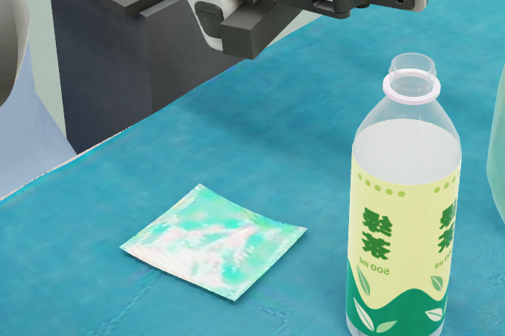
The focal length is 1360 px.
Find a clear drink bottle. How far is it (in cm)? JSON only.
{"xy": [393, 229], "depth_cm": 82.2}
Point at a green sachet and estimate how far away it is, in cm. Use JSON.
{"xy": [216, 226], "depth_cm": 98.6}
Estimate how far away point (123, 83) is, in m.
1.296
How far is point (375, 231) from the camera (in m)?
0.828
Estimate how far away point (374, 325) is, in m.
0.873
